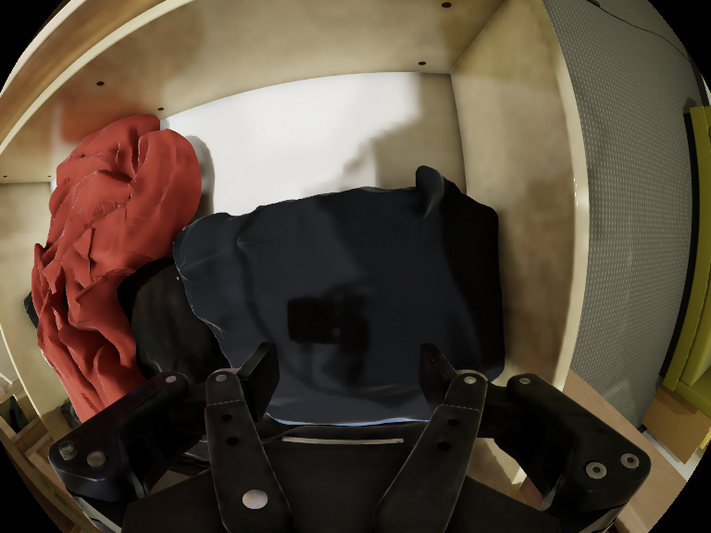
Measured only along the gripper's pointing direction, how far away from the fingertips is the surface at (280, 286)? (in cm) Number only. 4.9
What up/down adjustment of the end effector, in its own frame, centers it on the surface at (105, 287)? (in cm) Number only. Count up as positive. +3.0
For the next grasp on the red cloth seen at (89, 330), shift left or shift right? left
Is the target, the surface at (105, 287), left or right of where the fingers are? left
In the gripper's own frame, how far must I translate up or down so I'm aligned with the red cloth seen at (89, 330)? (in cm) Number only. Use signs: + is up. -1.1
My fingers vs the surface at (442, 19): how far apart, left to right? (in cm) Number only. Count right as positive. +6.1
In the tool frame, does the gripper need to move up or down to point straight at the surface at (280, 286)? up
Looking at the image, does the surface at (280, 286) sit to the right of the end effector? No.
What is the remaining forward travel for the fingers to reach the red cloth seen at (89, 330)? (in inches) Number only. 0.6
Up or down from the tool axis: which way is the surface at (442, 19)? up
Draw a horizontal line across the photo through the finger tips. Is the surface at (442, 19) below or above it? Above.
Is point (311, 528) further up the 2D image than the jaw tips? No.
